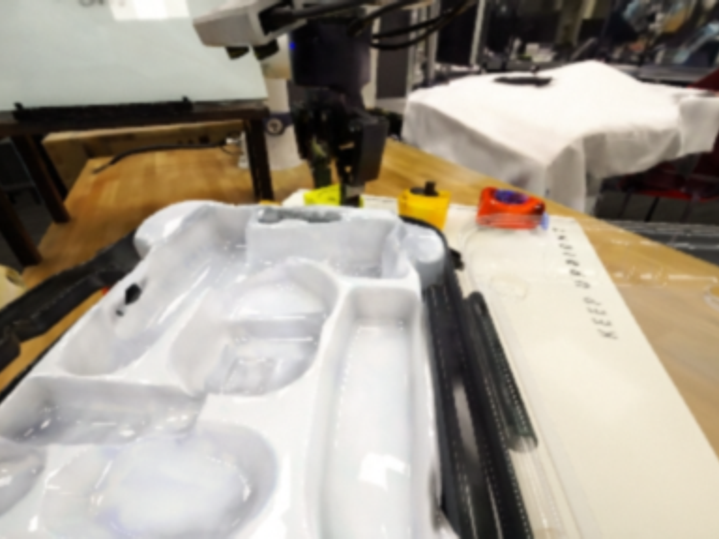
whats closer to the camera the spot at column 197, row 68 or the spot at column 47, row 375 the spot at column 47, row 375
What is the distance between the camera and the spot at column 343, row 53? 0.280 meters
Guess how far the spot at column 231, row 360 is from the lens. 0.178 meters
